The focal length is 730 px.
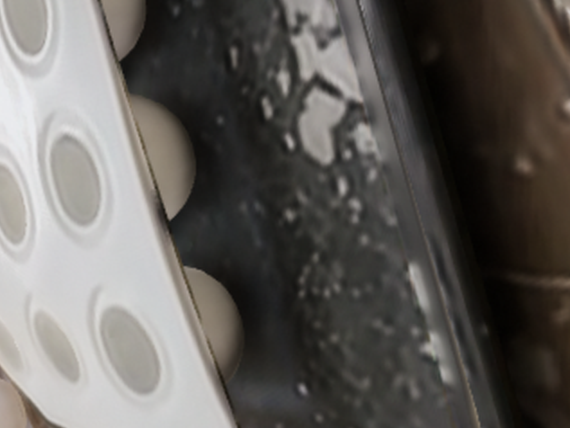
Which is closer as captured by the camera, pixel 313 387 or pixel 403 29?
pixel 403 29

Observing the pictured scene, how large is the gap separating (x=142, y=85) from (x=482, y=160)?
5.35 inches

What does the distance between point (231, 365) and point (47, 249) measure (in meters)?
0.077

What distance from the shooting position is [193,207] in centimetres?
25.3

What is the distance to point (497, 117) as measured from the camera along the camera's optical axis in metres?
0.159

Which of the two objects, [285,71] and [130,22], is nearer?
[285,71]

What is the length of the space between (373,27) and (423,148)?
0.089 ft

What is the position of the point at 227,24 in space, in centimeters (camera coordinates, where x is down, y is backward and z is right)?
(-5.6, -21.2, -1.7)

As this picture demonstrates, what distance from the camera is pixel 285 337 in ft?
0.764

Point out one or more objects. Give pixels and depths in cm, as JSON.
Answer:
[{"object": "white cavity mold", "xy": [47, 80], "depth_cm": 22.2}]

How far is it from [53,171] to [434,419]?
0.138 m

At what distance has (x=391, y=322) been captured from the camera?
196 millimetres

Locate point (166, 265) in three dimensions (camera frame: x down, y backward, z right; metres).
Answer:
(0.014, -0.203, -0.033)

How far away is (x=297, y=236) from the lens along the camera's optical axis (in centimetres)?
21.5

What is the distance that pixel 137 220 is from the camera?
8.08 inches

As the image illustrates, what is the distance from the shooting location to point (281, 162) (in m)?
0.211

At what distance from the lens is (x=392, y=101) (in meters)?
0.154

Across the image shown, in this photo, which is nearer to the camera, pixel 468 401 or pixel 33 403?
pixel 468 401
